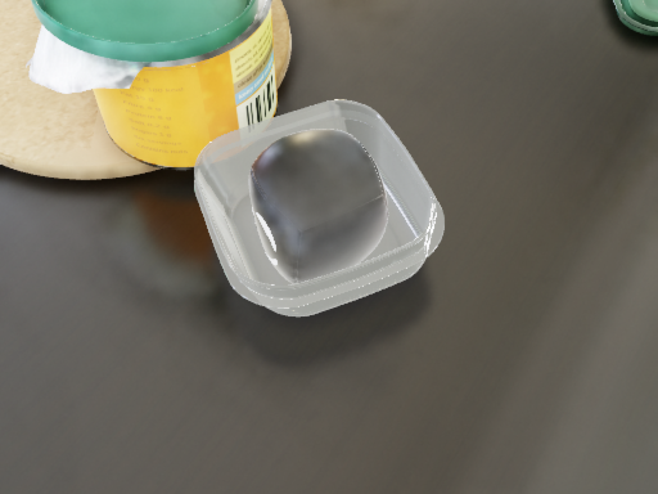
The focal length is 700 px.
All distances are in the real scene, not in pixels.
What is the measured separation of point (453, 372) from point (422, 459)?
0.037 metres

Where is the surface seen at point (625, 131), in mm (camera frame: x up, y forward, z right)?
(56, 340, 145)

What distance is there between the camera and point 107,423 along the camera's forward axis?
0.255 m

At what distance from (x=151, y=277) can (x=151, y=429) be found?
6.6 cm

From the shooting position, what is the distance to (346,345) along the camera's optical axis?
10.78 inches

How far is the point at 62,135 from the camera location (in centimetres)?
32.5

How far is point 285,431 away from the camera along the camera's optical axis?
254 millimetres

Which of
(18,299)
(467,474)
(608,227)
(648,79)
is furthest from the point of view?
(648,79)

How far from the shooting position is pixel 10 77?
1.141 feet

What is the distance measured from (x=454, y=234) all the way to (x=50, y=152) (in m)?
0.187

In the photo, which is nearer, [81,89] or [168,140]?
[81,89]

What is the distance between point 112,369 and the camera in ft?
0.878

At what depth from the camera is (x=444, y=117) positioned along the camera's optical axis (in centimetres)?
34.6

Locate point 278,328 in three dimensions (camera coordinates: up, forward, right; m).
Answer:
(-0.033, 0.278, -0.020)

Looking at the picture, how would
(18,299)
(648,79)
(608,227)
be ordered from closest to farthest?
1. (18,299)
2. (608,227)
3. (648,79)

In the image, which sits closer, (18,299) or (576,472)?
(576,472)

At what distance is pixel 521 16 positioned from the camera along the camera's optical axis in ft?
1.286

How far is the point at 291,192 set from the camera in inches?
9.83

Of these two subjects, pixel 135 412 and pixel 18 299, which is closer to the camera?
pixel 135 412

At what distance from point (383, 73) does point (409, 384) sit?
6.85 inches

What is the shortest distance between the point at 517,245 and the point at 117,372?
0.173m

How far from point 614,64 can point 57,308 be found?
30.1cm

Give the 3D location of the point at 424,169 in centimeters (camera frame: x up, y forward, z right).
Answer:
(3.6, 32.6, 4.5)
